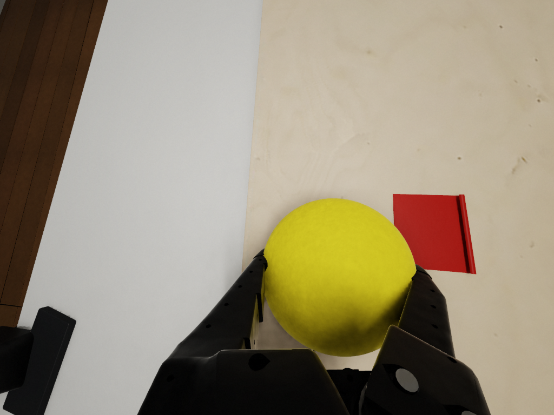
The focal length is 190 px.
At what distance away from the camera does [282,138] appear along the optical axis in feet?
0.501

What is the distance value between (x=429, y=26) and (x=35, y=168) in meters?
1.786

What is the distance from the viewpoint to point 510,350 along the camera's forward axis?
0.368 ft

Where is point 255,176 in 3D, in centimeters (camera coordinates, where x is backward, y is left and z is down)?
(-15.0, 1.7, -2.4)

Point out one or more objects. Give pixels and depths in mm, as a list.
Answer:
- yellow ball (327, 260): 82 mm

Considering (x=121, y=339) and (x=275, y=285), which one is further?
(x=121, y=339)

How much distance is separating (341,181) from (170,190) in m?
0.144

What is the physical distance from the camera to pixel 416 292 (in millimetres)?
78

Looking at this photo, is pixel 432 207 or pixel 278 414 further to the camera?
pixel 432 207

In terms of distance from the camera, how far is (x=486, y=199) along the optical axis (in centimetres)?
12.7

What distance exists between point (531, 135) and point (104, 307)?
0.340 m

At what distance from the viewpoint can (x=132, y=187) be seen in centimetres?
17.7

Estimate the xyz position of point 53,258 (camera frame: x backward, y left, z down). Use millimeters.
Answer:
(-176, 202, 46)

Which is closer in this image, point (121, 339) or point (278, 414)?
point (278, 414)

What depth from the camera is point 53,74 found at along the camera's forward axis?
4.000ft

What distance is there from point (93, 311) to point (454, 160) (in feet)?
0.987

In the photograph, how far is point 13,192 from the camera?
1.108 metres

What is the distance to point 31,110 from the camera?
1.194 metres
